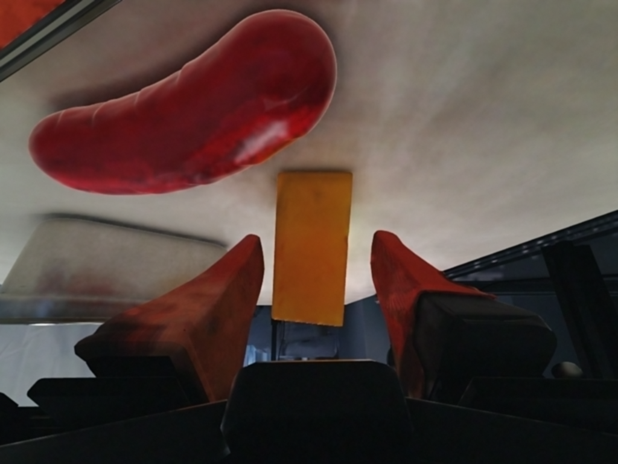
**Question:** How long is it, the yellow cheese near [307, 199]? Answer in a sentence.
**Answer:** That's around 7.0 cm.

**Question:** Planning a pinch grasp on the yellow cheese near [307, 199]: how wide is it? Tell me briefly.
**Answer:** Roughly 3.4 cm.

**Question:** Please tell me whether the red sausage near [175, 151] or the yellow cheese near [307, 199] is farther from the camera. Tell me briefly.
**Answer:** the yellow cheese

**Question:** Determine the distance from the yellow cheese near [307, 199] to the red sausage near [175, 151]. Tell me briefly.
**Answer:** ~6.3 cm

